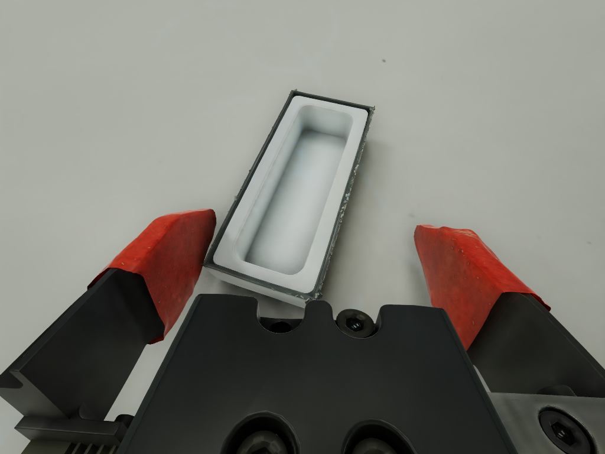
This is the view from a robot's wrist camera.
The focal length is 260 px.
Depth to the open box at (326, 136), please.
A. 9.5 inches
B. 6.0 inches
B
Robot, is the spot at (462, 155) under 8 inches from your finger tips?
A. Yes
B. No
A
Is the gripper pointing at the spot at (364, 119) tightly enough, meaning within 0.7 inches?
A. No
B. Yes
A
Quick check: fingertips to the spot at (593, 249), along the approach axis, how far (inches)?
0.4 inches
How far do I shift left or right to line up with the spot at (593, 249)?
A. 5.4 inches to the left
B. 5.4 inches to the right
B
